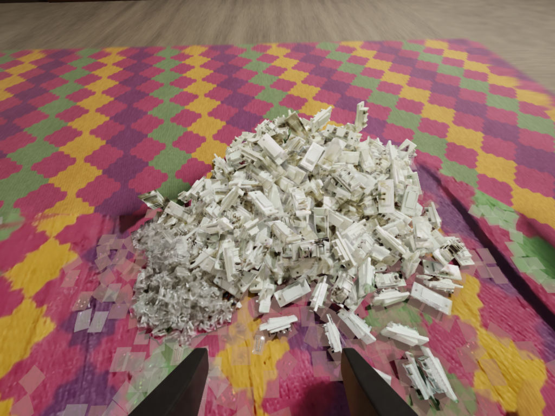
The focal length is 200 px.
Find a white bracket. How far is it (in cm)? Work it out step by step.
Position in the image: (364, 151)
Endpoints: (358, 144), (370, 172)
Span in pixels = sqrt((370 - 358)**2 + (172 - 144)**2) = 30 px
True span ~ 5.5 cm
Distance from the camera = focal length * true span / span in pixels = 200 * 5.5 / 30 = 36.7 cm
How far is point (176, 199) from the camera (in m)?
0.436
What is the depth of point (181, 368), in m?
0.062
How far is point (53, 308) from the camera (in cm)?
32.2
